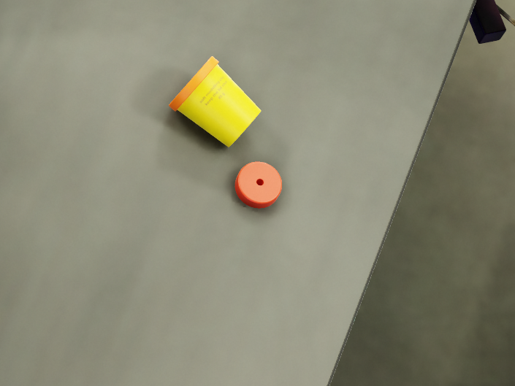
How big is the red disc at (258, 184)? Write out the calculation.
Actual size ≈ 3.5 cm
Opposite edges: (248, 205), (268, 164)
Apparent size = √((268 − 248)² + (205 − 164)²) = 46 px
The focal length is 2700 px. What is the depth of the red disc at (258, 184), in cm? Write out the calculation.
Distance = focal length × actual size / apparent size = 2700 × 3.5 / 46 = 205.4 cm
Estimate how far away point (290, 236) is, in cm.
199.6
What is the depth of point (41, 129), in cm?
200.5
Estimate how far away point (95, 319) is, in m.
1.945
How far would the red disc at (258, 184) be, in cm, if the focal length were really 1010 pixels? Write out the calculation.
Distance = focal length × actual size / apparent size = 1010 × 3.5 / 46 = 76.8 cm
